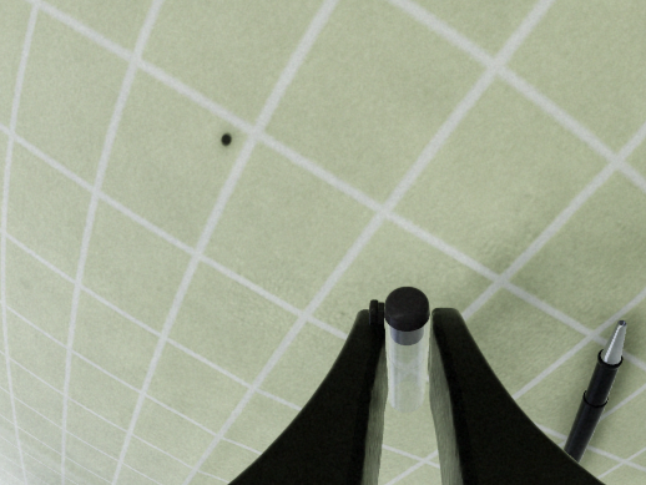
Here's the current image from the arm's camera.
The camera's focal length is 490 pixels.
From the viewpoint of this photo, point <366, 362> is 9 centimeters away.
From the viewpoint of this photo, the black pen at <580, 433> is 15 centimeters away.
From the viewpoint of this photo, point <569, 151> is 11 centimeters away.
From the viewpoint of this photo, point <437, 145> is 11 centimeters away.
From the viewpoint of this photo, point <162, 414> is 21 centimeters away.
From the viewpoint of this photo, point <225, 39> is 11 centimeters away.
